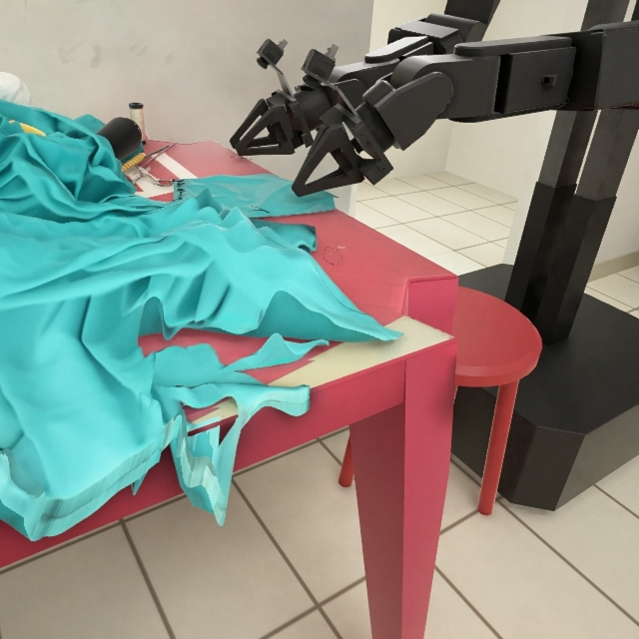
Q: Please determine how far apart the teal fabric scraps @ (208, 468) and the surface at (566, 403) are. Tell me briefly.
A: Close to 0.991 m.
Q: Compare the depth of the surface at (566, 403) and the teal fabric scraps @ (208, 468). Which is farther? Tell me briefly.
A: The surface at (566, 403), I'd say.
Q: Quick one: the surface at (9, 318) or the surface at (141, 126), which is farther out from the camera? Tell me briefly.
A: Farther: the surface at (141, 126)
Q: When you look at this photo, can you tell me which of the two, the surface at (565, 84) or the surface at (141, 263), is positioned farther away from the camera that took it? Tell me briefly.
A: The surface at (565, 84), I'd say.
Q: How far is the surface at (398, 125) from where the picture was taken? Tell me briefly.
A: Maybe 0.590 m.
